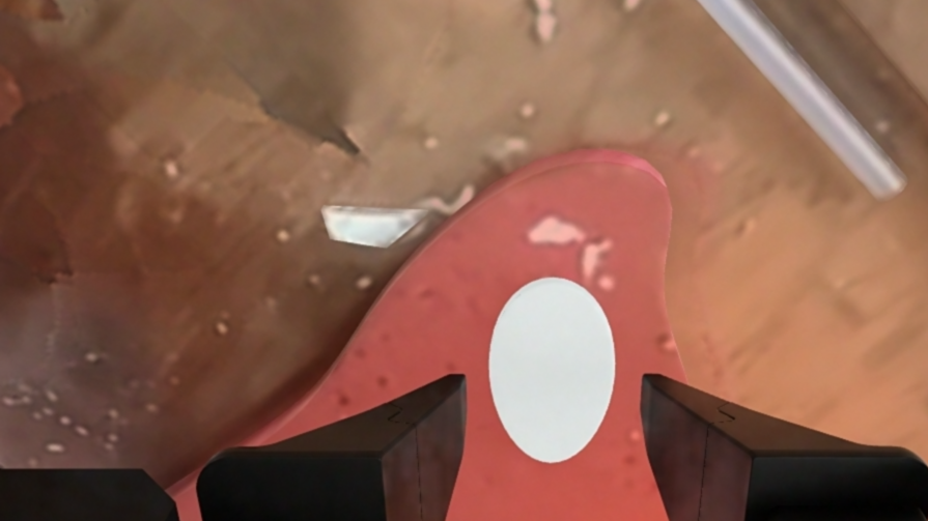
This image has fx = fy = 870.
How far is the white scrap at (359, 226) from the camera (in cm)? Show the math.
Real size ≈ 2.1 cm
Edges: (325, 225), (410, 228)
Size in the image = √((410 − 325)² + (228 − 225)²) = 85 px
Depth = focal length × real size / size in the image = 870 × 2.1 / 85 = 21.5 cm
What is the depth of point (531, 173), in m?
0.201
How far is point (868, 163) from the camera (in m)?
0.202
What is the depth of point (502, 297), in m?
0.211
